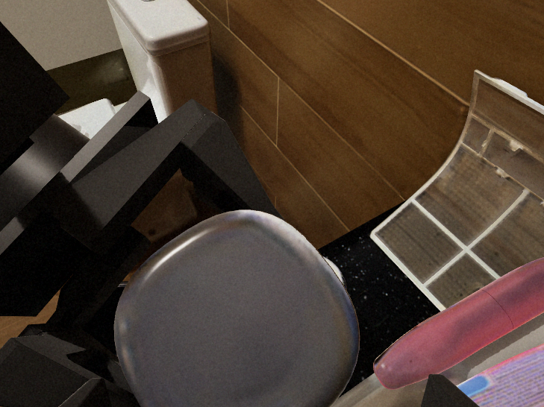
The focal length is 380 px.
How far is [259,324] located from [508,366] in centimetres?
25.3

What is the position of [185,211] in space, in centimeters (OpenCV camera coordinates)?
(-31.9, 2.9, 140.8)

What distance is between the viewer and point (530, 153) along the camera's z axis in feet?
1.248

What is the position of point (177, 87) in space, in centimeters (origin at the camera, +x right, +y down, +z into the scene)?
(-22.1, -27.0, 88.9)

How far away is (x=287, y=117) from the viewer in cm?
82.9

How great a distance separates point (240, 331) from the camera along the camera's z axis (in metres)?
0.101

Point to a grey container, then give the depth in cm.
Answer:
[207,352], 9.9 cm

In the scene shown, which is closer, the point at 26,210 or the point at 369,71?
the point at 26,210

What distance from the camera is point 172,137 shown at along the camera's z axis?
151 millimetres

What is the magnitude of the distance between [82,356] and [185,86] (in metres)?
0.827

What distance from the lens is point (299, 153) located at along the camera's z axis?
0.852 metres

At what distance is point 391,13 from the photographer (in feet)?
1.537

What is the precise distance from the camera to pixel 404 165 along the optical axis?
1.862 ft

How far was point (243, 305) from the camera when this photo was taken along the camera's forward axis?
10.4cm

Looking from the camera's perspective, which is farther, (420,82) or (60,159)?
(420,82)

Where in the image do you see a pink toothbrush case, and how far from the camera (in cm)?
[398,367], 26.2 cm

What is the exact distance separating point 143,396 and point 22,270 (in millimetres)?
86

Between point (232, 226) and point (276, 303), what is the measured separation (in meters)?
0.025
